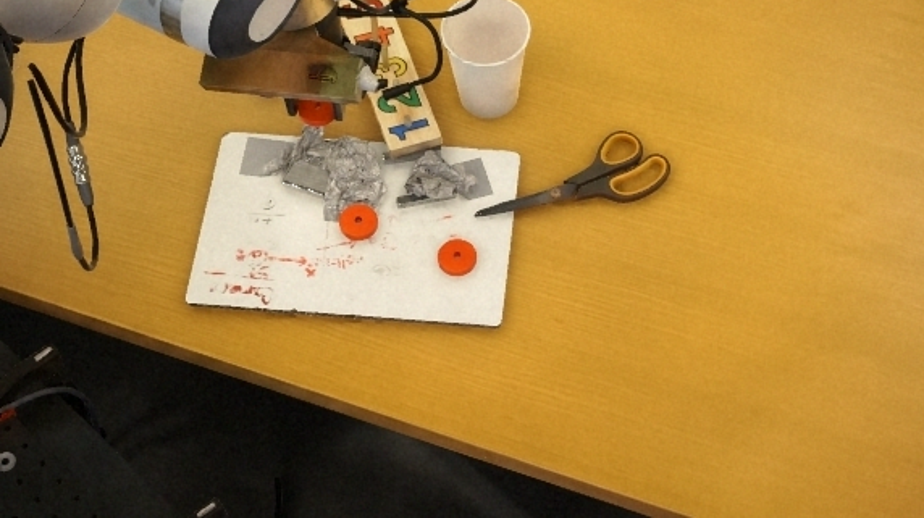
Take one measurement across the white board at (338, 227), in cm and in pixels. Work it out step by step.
True size ≈ 29.9 cm
Edge pixels: (203, 217), (510, 240)
Apparent size = sqrt((510 - 203)^2 + (240 - 217)^2) = 308 px
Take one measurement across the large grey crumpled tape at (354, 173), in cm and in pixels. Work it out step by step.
True size ≈ 10.2 cm
Edge pixels: (295, 145), (379, 201)
Apparent size = sqrt((379 - 295)^2 + (201 - 145)^2) = 101 px
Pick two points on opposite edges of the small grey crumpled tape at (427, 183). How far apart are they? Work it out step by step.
True size ≈ 5.3 cm
Edge pixels: (410, 168), (459, 190)
Apparent size = sqrt((459 - 410)^2 + (190 - 168)^2) = 54 px
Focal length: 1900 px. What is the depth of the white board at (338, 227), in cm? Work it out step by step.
Distance from the camera = focal length * true size / apparent size = 1900 * 29.9 / 308 = 184.4 cm
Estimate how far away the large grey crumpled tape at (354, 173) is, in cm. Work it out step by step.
Distance from the camera = focal length * true size / apparent size = 1900 * 10.2 / 101 = 191.9 cm
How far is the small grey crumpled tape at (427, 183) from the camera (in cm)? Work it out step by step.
Distance from the camera = focal length * true size / apparent size = 1900 * 5.3 / 54 = 186.5 cm
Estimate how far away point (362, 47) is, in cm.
169.3
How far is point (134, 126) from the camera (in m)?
1.919
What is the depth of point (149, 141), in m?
1.909
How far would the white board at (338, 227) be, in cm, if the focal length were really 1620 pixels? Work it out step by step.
Distance from the camera = focal length * true size / apparent size = 1620 * 29.9 / 308 = 157.3 cm
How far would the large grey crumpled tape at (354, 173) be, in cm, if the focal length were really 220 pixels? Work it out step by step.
Distance from the camera = focal length * true size / apparent size = 220 * 10.2 / 101 = 22.2 cm
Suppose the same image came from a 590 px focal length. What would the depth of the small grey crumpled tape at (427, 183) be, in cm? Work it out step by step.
Distance from the camera = focal length * true size / apparent size = 590 * 5.3 / 54 = 57.9 cm
